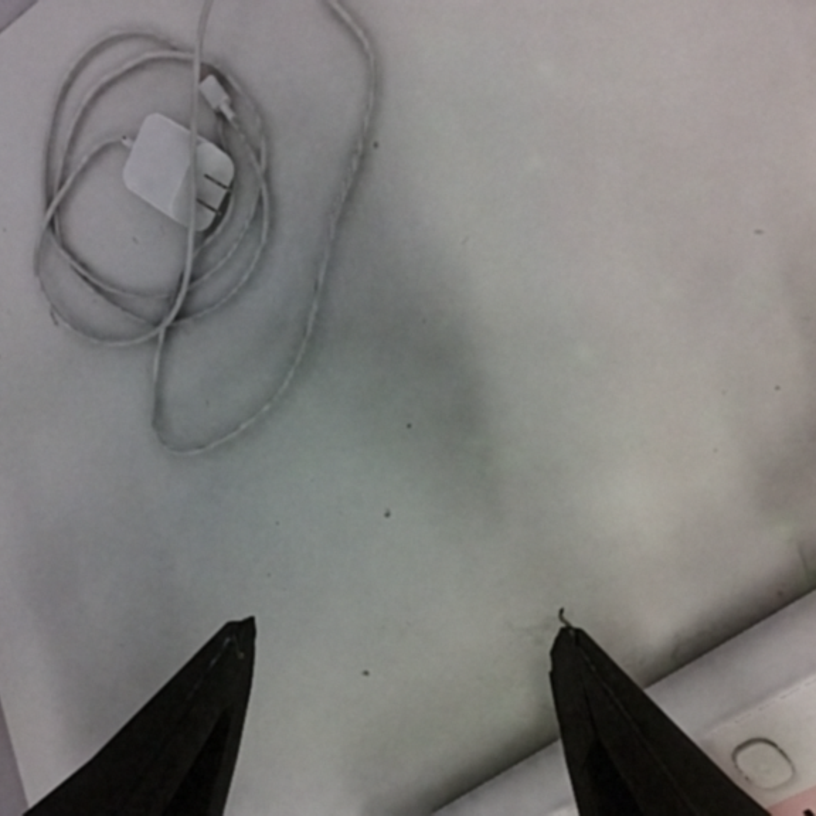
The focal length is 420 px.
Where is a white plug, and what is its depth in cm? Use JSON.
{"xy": [167, 153], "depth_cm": 21.1}
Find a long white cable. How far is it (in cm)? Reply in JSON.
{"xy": [75, 268], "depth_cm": 26.8}
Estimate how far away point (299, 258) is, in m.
0.225
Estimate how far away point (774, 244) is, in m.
0.167
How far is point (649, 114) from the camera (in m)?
0.176
